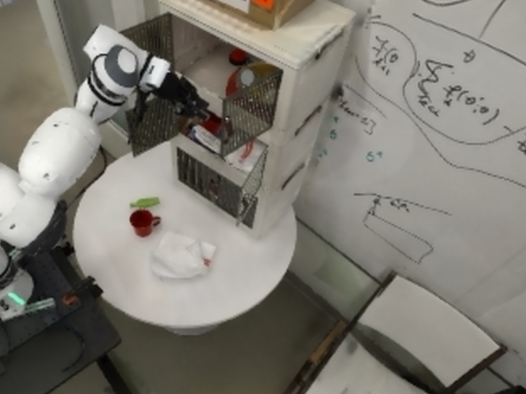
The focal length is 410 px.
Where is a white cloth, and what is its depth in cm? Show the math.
Position in the image: (196, 258)
Opposite edges: (151, 249), (207, 267)
Span in pixels = √((207 − 151)² + (267 − 249)²) = 59 px
Actual span ≈ 23.2 cm
Distance = focal length × actual span / span in pixels = 410 × 23.2 / 59 = 161.2 cm
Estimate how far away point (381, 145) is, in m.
1.363
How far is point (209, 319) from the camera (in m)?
1.489
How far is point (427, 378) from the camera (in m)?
1.971
